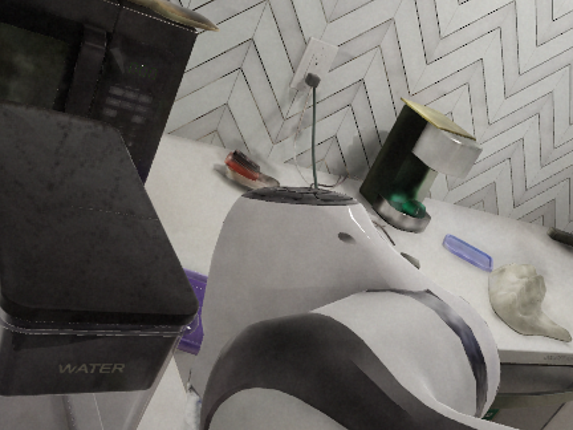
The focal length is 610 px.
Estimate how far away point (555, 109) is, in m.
1.802
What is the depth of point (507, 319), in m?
1.291
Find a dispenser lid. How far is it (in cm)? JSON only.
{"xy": [66, 268], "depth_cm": 39.0}
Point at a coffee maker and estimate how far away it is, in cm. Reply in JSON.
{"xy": [402, 177], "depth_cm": 146.9}
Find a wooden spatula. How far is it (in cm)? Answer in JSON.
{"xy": [167, 8], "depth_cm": 76.7}
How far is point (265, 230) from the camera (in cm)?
32.5
